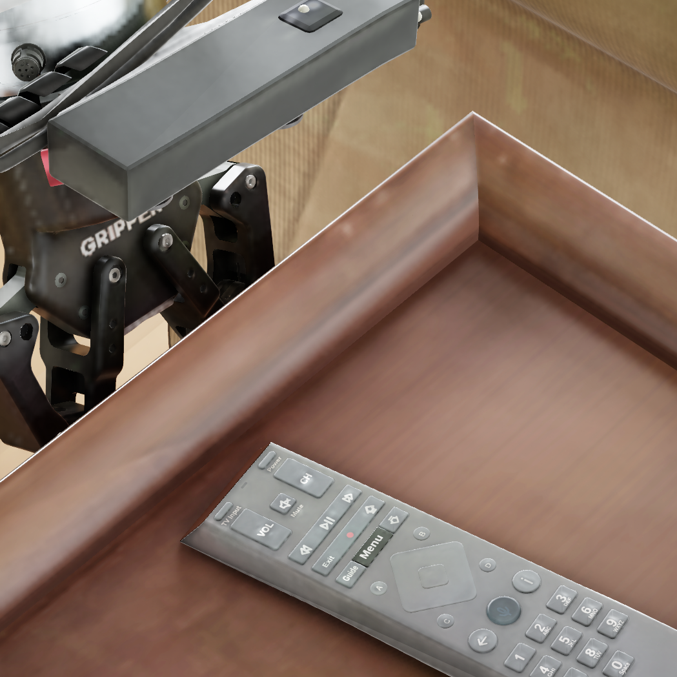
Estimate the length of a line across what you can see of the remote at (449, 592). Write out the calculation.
True size ~ 4.7 cm
Opposite edges: (417, 659), (477, 537)
Size in pixels = sqrt((477 - 417)**2 + (659 - 537)**2) = 136 px
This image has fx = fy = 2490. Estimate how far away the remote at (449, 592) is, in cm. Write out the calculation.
Depth = focal length * true size / size in pixels = 2490 * 4.7 / 136 = 86.1 cm
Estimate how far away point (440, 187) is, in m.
0.923
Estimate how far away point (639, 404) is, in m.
0.885
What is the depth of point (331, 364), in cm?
89.5
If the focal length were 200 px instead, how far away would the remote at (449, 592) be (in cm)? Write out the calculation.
Depth = focal length * true size / size in pixels = 200 * 4.7 / 136 = 6.9 cm
